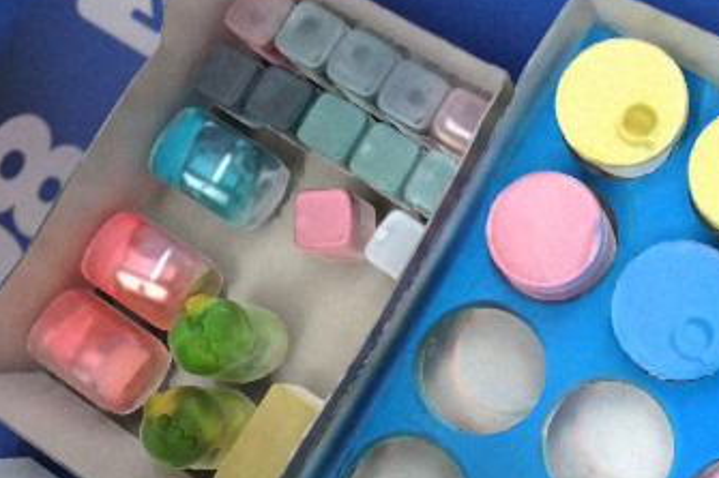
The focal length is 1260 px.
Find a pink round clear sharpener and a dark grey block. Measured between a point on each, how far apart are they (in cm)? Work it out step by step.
Pink round clear sharpener: pixel (78, 344), depth ~ 48.4 cm
Dark grey block: pixel (219, 71), depth ~ 49.8 cm
Gap in the image plane ~ 11.8 cm
Depth gap = 49.8 - 48.4 = 1.4 cm
Total distance = sqrt(gap in the image plane**2 + depth gap**2) = sqrt(11.8**2 + 1.4**2) = 11.9 cm
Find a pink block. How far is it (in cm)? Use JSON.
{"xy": [338, 211], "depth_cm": 47.8}
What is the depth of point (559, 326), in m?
0.463
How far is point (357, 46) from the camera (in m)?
0.485
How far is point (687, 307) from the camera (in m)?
0.436
